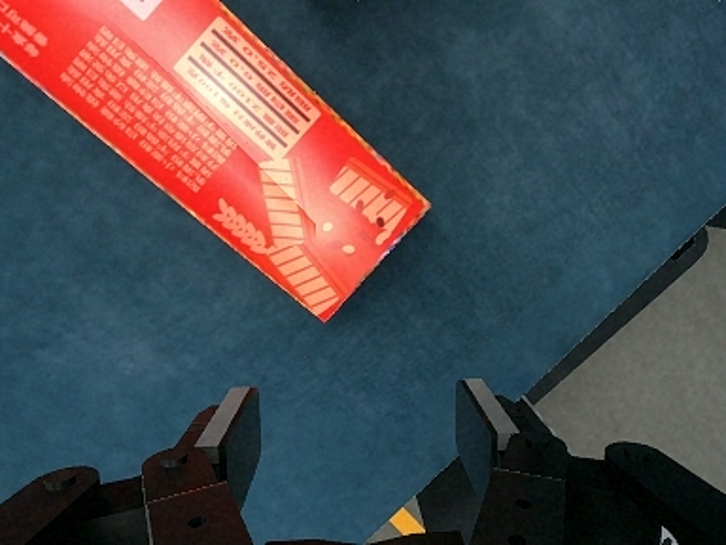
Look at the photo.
In camera coordinates, the orange box at <320, 178> has a depth of 266 mm.
The distance from the camera to the surface at <594, 281> is 343 mm.
The orange box at <320, 178> lies at a distance from the surface at <307, 292> of about 60 mm.
The surface at <564, 165> and the surface at <602, 464> are 257 mm apart.
Measured from the camera, the surface at <125, 455> is 343 mm away.
The z-distance from the camera to the surface at <564, 165> is 326 mm.
Along the camera's viewing axis, the surface at <40, 472> is 341 mm out.
The z-distance from the camera to the surface at <307, 292> is 277 mm.
